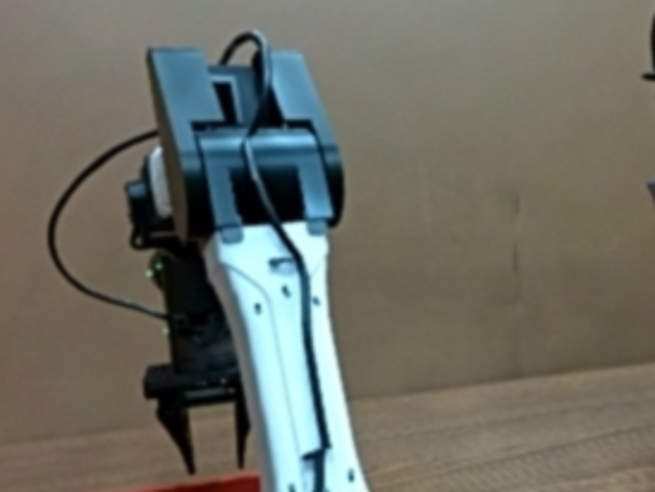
How far off is the spot at pixel x=297, y=134 from whoever took this picture, in cm?
Answer: 48.3 centimetres
Report the depth value at the spot at pixel x=170, y=96. Give it in cm.
Answer: 47.8 centimetres
How far is the spot at pixel x=99, y=345 from where the picture was taken, in cm?
Answer: 114.5 centimetres
I want to know how far the spot at pixel x=496, y=247 is from the camera. Give it in cm.
Answer: 119.3 centimetres
